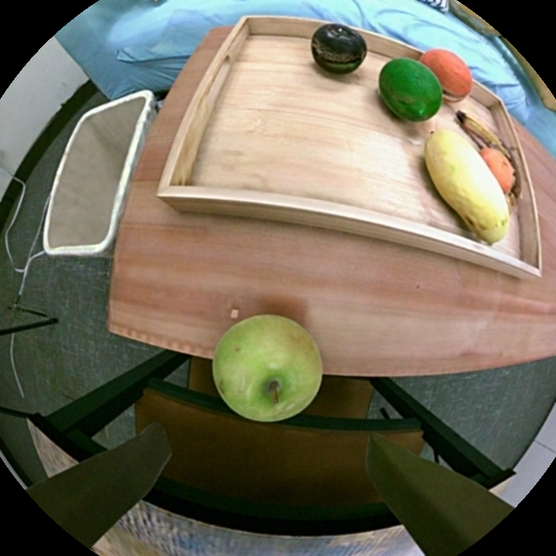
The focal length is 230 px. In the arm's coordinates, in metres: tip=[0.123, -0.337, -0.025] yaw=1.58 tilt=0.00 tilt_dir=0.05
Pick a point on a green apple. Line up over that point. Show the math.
Green apple: pixel (260, 383)
Where the gripper would land: (266, 397)
Gap right in the picture ≈ -0.003 m
Gap up in the picture ≈ 0.009 m
Picture right, in the arm's axes = (cos(yaw), sin(yaw)) = (cos(1.58), sin(1.58)) = (-0.009, 1.000)
Picture up, in the arm's axes = (-sin(yaw), cos(yaw)) = (-1.000, -0.009)
Move = gap right × picture right + gap up × picture up = -0.003 × (-0.009, 1.000) + 0.009 × (-1.000, -0.009) = (-0.009, -0.003) m
New position = tip + move = (0.123, -0.337) + (-0.009, -0.003) = (0.114, -0.340) m
Distance to move = √((-0.009)² + (-0.003)²) = 0.009 m
Lined up already (within 0.02 m)? 0.009 < 0.02, so yes
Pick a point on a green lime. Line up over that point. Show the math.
Green lime: pixel (396, 83)
Where the gripper would land: (266, 397)
Gap right in the picture ≈ 0.113 m
Gap up in the picture ≈ 0.244 m
Picture right, in the arm's axes = (cos(yaw), sin(yaw)) = (cos(1.58), sin(1.58)) = (-0.009, 1.000)
Picture up, in the arm's axes = (-sin(yaw), cos(yaw)) = (-1.000, -0.009)
Move = gap right × picture right + gap up × picture up = 0.113 × (-0.009, 1.000) + 0.244 × (-1.000, -0.009) = (-0.245, 0.111) m
New position = tip + move = (0.123, -0.337) + (-0.245, 0.111) = (-0.122, -0.226) m
Distance to move = √((-0.245)² + 0.111²) = 0.269 m
Lined up already (within 0.02 m)? 0.269 ≥ 0.02, so no
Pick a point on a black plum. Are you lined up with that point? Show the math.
Black plum: pixel (335, 42)
Where the gripper would land: (266, 397)
Gap right in the picture ≈ 0.061 m
Gap up in the picture ≈ 0.293 m
Picture right, in the arm's axes = (cos(yaw), sin(yaw)) = (cos(1.58), sin(1.58)) = (-0.009, 1.000)
Picture up, in the arm's axes = (-sin(yaw), cos(yaw)) = (-1.000, -0.009)
Move = gap right × picture right + gap up × picture up = 0.061 × (-0.009, 1.000) + 0.293 × (-1.000, -0.009) = (-0.294, 0.058) m
New position = tip + move = (0.123, -0.337) + (-0.294, 0.058) = (-0.171, -0.279) m
Distance to move = √((-0.294)² + 0.058²) = 0.300 m
Lined up (within 0.02 m)? 0.300 ≥ 0.02, so no
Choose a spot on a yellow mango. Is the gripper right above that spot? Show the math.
Yellow mango: pixel (467, 166)
Where the gripper would land: (266, 397)
Gap right in the picture ≈ 0.158 m
Gap up in the picture ≈ 0.157 m
Picture right, in the arm's axes = (cos(yaw), sin(yaw)) = (cos(1.58), sin(1.58)) = (-0.009, 1.000)
Picture up, in the arm's axes = (-sin(yaw), cos(yaw)) = (-1.000, -0.009)
Move = gap right × picture right + gap up × picture up = 0.158 × (-0.009, 1.000) + 0.157 × (-1.000, -0.009) = (-0.158, 0.157) m
New position = tip + move = (0.123, -0.337) + (-0.158, 0.157) = (-0.035, -0.180) m
Distance to move = √((-0.158)² + 0.157²) = 0.223 m
Lined up (within 0.02 m)? 0.223 ≥ 0.02, so no
